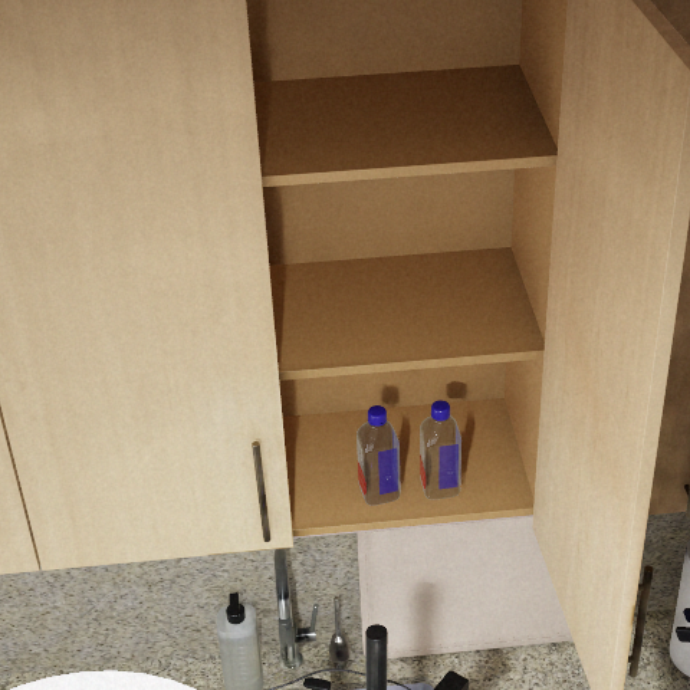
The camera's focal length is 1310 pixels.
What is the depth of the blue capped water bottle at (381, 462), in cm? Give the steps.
True size ~ 6.8 cm
Edges: (358, 464), (399, 462)
Size in the image = sqrt((399 - 358)**2 + (464 - 462)**2) = 41 px
Distance from the camera = focal length * true size / size in the image = 1310 * 6.8 / 41 = 217.3 cm
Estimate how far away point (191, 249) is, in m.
1.77
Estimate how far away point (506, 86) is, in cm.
193.6
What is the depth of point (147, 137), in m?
1.66
